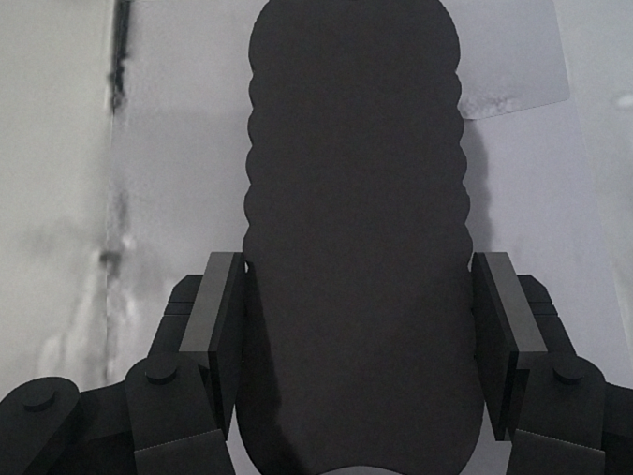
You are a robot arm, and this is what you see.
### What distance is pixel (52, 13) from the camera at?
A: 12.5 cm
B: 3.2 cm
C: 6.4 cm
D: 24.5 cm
D

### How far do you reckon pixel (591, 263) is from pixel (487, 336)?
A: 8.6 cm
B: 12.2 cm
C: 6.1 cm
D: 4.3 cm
A

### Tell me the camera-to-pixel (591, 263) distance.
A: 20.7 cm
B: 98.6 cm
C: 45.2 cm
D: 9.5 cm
A

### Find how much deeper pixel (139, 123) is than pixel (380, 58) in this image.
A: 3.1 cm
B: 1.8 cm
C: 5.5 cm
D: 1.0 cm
C

